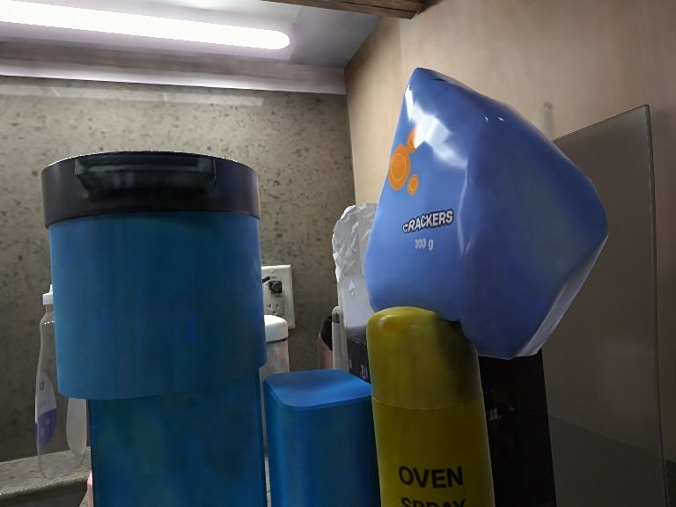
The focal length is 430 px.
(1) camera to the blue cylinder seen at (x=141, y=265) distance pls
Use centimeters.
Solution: 19.7 cm
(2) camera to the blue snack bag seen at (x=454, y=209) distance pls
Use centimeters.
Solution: 23.4 cm
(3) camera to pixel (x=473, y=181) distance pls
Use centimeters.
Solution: 22.5 cm
